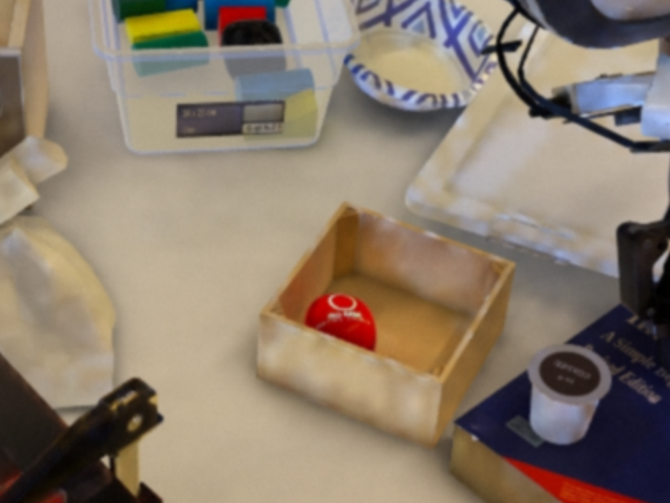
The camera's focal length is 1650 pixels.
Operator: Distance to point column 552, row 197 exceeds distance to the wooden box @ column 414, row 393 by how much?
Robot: 169 mm
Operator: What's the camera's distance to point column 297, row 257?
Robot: 1224 mm
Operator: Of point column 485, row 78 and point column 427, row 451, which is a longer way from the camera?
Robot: point column 485, row 78
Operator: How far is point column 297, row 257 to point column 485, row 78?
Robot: 244 mm
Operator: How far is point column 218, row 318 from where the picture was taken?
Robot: 1171 mm
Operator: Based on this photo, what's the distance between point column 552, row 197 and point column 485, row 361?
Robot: 152 mm
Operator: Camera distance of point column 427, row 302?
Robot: 1192 mm
